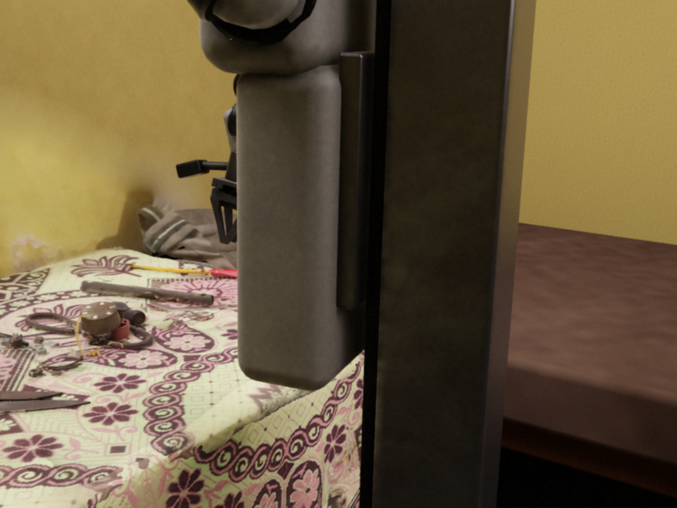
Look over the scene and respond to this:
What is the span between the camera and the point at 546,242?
1963 millimetres

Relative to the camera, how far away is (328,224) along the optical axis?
733mm

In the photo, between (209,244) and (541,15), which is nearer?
(209,244)

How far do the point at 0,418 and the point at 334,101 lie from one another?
1.657ft

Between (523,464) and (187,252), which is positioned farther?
(523,464)

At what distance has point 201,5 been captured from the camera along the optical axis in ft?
1.988

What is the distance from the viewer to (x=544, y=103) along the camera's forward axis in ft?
7.019

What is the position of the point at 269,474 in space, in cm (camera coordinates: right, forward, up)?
(-8.1, 101.3, -25.9)

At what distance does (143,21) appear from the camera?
160.1 centimetres

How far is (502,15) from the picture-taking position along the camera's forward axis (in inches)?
26.13

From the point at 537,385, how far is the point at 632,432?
0.461 ft

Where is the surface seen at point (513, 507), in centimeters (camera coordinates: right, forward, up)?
(32.4, 161.8, -47.1)

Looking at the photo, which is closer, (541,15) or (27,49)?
(27,49)

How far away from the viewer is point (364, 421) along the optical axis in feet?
2.625

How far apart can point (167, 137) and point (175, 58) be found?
15.5cm

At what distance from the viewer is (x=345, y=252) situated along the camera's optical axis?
2.456 feet

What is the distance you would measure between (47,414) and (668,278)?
1.236m
